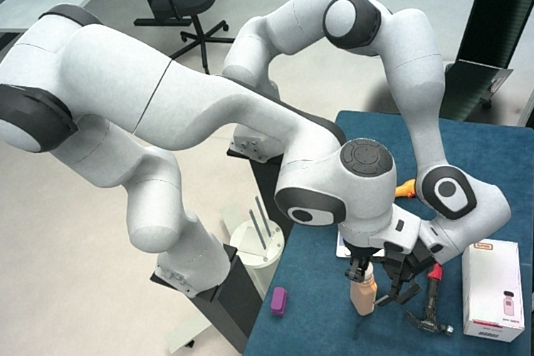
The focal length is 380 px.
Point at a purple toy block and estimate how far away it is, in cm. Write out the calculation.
Location: (278, 307)
Edge pixels: (276, 315), (281, 287)
Size in pixels = √((281 − 276)² + (315 − 287)²) = 28 px
True size ≈ 7.0 cm
Depth = focal length × true size / size in pixels = 380 × 7.0 / 28 = 95.0 cm
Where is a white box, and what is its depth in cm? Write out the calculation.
Location: (491, 278)
Edge pixels: (492, 240), (494, 339)
Size in pixels = √((494 − 492)² + (339 − 240)²) = 99 px
True size ≈ 22.1 cm
Depth = focal length × true size / size in pixels = 380 × 22.1 / 99 = 84.8 cm
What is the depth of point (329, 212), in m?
0.548
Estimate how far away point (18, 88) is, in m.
0.450
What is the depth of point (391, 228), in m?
0.604
